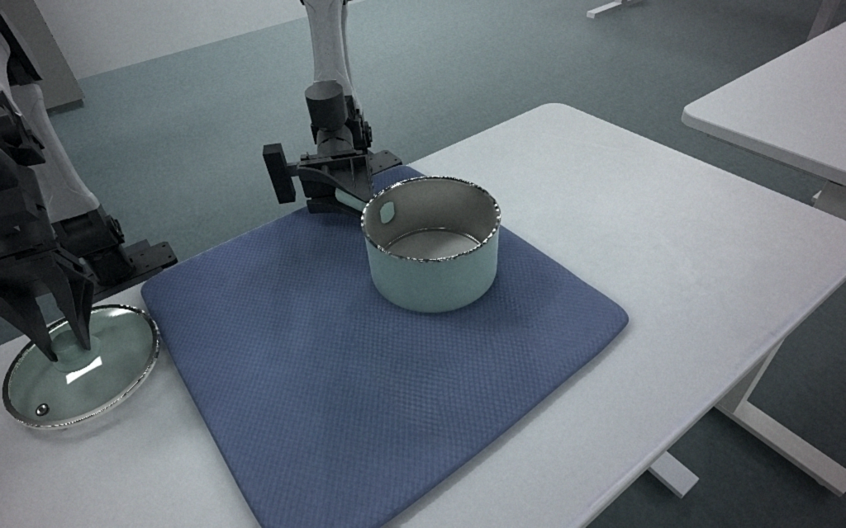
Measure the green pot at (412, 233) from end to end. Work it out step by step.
Physical size ≈ 15.5 cm
Edges: (367, 253), (498, 235)
Apparent size = √((498 − 367)² + (253 − 235)²) = 132 px
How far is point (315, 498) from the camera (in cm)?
47.1
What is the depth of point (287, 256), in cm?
73.0
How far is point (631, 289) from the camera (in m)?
0.66
